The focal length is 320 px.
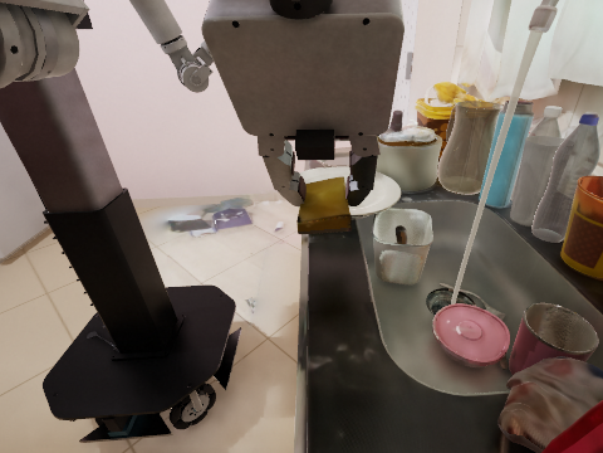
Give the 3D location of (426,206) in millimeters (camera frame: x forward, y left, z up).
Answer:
(704, -295, 45)

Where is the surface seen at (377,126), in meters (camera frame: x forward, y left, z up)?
(0.319, -0.081, 0.103)

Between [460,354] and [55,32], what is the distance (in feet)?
1.973

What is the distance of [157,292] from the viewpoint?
3.494ft

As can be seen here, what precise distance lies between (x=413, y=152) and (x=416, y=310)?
349 mm

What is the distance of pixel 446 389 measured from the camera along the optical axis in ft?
1.380

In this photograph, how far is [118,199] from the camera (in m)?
0.894

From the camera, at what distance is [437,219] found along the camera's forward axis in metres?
0.716

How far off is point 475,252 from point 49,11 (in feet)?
2.512

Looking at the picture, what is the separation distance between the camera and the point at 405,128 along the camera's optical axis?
0.738 metres

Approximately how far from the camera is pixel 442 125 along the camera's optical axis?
32.00 inches

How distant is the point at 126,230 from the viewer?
3.016ft

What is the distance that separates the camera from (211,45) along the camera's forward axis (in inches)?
10.19

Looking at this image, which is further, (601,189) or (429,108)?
(429,108)

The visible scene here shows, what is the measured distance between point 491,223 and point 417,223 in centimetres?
16.2

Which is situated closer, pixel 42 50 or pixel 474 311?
pixel 42 50

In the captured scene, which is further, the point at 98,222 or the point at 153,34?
the point at 153,34
